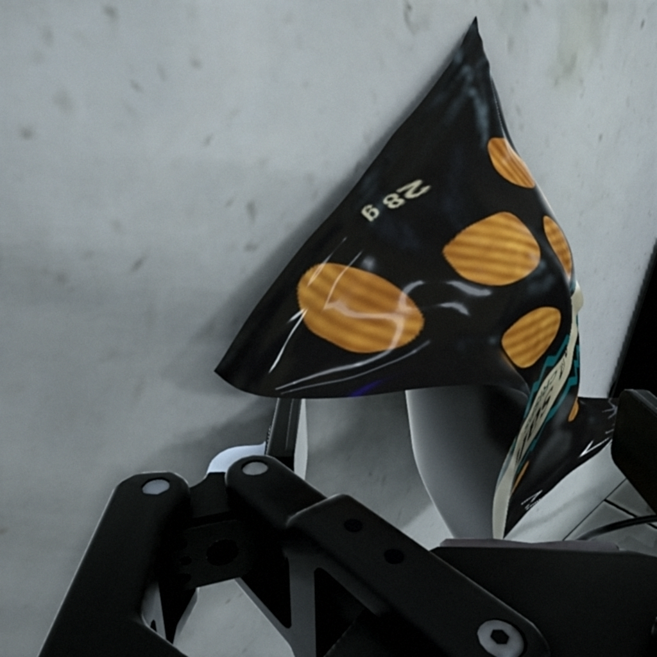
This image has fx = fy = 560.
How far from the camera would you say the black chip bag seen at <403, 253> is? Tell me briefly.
Roughly 0.139 m from the viewpoint.
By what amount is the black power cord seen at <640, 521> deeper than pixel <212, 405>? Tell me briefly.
The gap is 0.212 m.
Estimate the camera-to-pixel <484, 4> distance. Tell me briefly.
0.166 m or so.
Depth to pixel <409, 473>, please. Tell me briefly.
Somewhere near 0.231 m.
